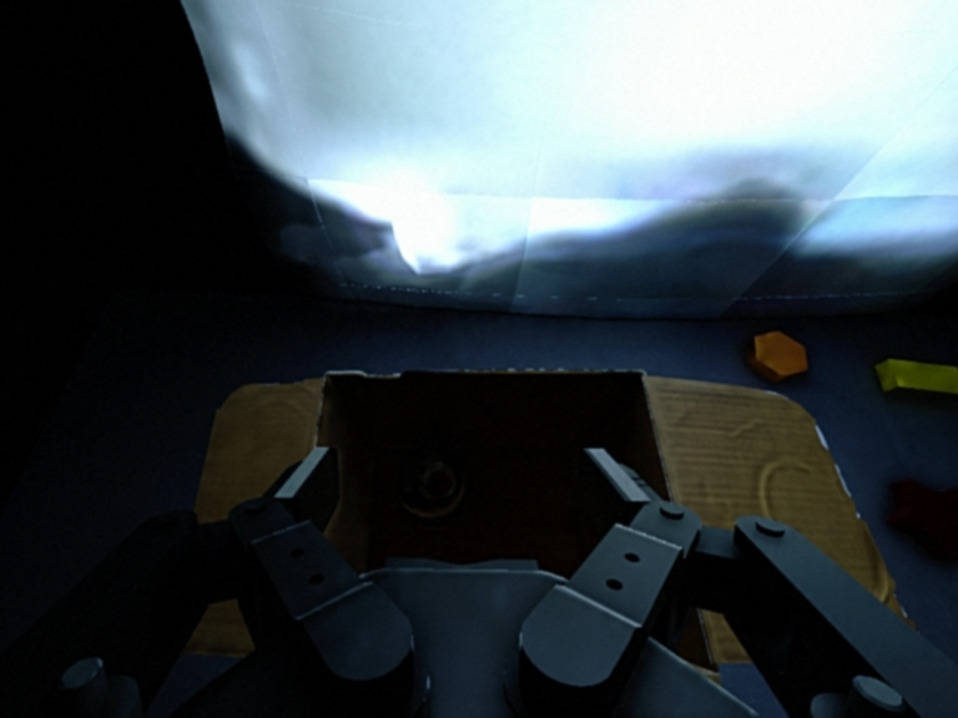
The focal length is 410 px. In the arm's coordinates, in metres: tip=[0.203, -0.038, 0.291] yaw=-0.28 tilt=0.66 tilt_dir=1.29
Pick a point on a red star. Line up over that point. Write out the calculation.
Red star: at (931, 519)
Going straight down, the gripper lands at: (453, 524)
Offset right in the picture: about 0.383 m
Offset up in the picture: about 0.007 m
Picture right, in the arm's axes = (cos(yaw), sin(yaw)) = (cos(-0.28), sin(-0.28)) = (0.961, -0.276)
Picture up, in the arm's axes = (-sin(yaw), cos(yaw)) = (0.276, 0.961)
Move = offset right * picture right + offset up * picture up = 0.383 * (0.961, -0.276) + 0.007 * (0.276, 0.961) = (0.370, -0.099) m
Goal = tip + move = (0.203, -0.038) + (0.370, -0.099) = (0.573, -0.137) m
Distance to move = sqrt(0.370^2 + (-0.099)^2) = 0.383 m
Lined up already (within 0.02 m)? 0.383 >= 0.02, so no
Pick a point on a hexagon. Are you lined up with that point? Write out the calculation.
Hexagon: at (761, 357)
Going straight down, the gripper lands at: (453, 524)
Offset right in the picture: about 0.302 m
Offset up in the picture: about 0.155 m
Picture right, in the arm's axes = (cos(yaw), sin(yaw)) = (cos(-0.28), sin(-0.28)) = (0.961, -0.276)
Picture up, in the arm's axes = (-sin(yaw), cos(yaw)) = (0.276, 0.961)
Move = offset right * picture right + offset up * picture up = 0.302 * (0.961, -0.276) + 0.155 * (0.276, 0.961) = (0.333, 0.066) m
Goal = tip + move = (0.203, -0.038) + (0.333, 0.066) = (0.536, 0.028) m
Distance to move = sqrt(0.333^2 + 0.066^2) = 0.339 m
Lined up (within 0.02 m)? 0.339 >= 0.02, so no
